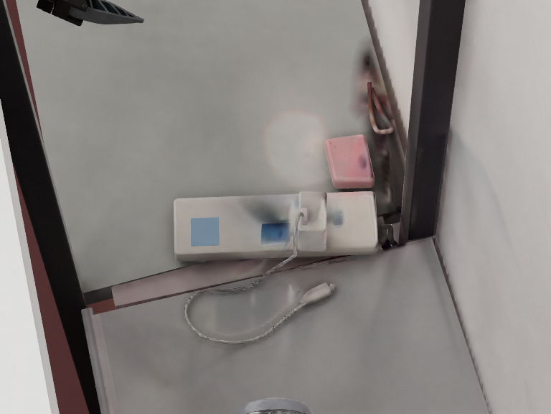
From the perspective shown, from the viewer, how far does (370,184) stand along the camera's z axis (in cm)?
207.7

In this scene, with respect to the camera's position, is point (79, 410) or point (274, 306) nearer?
point (274, 306)

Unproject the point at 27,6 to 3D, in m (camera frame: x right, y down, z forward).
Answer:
(-0.283, -0.228, 2.202)

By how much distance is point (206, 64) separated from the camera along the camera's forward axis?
2163 millimetres

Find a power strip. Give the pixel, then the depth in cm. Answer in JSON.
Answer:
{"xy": [244, 224], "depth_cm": 204.4}

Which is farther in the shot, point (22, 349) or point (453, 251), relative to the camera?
point (453, 251)

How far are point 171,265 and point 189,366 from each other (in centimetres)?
11.6

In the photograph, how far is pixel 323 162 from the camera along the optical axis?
6.904 ft

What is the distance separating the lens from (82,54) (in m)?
2.172

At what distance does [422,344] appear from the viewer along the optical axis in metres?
2.010

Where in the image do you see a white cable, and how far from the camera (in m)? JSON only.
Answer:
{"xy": [323, 288], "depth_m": 2.031}

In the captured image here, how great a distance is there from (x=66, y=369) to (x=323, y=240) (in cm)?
89.9

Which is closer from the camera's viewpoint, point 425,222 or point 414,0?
point 414,0

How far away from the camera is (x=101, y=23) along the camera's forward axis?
196.6cm

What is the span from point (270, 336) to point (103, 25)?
0.426 meters

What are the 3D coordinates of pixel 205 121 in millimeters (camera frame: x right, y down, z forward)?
(-77, -95, 2131)

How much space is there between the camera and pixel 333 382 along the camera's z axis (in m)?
1.993

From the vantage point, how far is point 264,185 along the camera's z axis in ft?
6.868

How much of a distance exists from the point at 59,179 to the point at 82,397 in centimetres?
74.5
